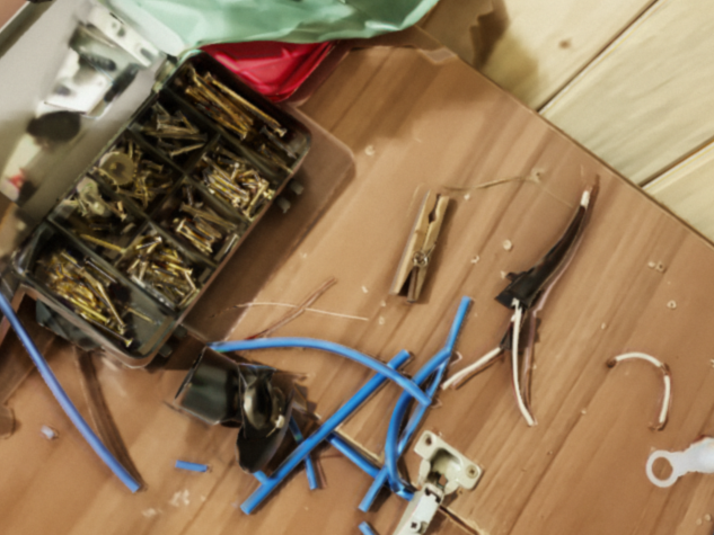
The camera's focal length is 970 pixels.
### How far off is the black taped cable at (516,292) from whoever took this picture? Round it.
The camera is 0.60m from the black taped cable at (516,292).

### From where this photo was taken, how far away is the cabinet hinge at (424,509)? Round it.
Close to 0.56m.

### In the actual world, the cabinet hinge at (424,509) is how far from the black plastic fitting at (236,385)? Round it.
Around 0.13m, point to point.

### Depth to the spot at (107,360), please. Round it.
That's 0.54m.

